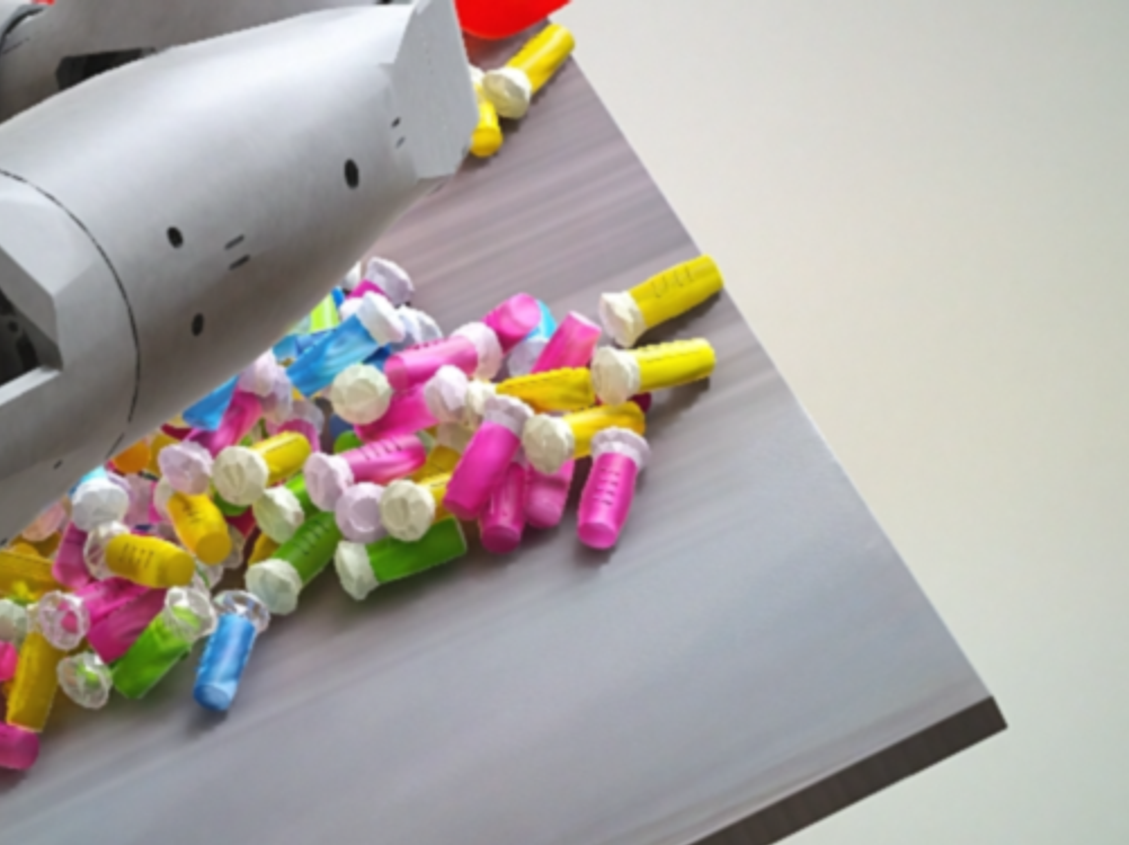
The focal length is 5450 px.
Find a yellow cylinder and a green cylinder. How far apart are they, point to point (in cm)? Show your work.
Yellow cylinder: pixel (269, 460), depth ≈ 236.9 cm
Green cylinder: pixel (361, 564), depth ≈ 233.6 cm
Offset in the image plane ≈ 6.1 cm
Depth offset = 236.9 - 233.6 = 3.3 cm
Distance = √(offset in the image plane² + depth offset²) = √(6.1² + 3.3²) = 6.9 cm
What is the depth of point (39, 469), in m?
1.71
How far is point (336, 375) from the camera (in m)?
2.38
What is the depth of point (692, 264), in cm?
241.0
